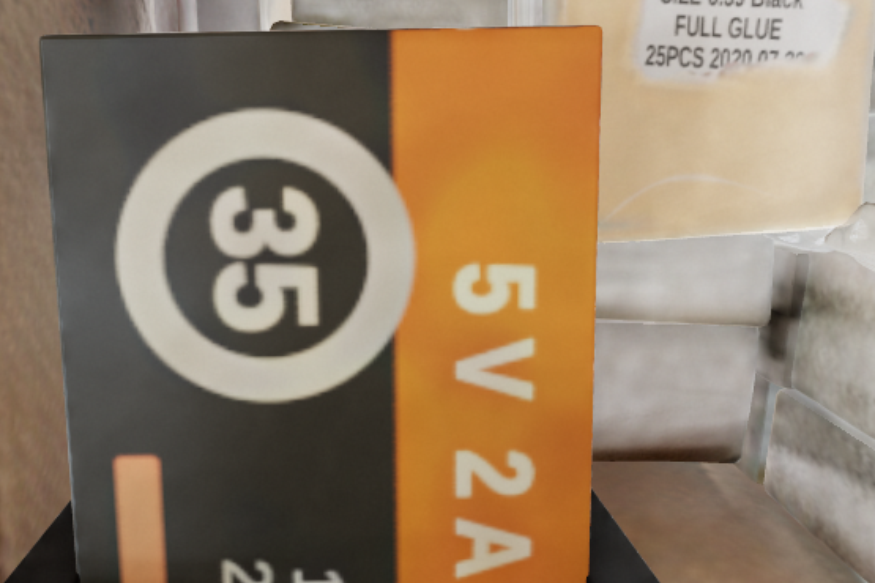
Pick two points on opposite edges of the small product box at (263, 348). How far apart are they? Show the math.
Real size ~ 7.6 cm
Edges: (60, 348), (594, 348)
Size in pixels = 594 - 60 = 534 px
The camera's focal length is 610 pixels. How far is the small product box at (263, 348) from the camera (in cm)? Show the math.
Distance from the camera = focal length * real size / size in pixels = 610 * 7.6 / 534 = 8.7 cm
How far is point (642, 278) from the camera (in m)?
0.208
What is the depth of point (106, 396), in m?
0.088
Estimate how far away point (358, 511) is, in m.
0.090
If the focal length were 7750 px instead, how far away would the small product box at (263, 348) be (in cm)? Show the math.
Distance from the camera = focal length * real size / size in pixels = 7750 * 7.6 / 534 = 110.3 cm
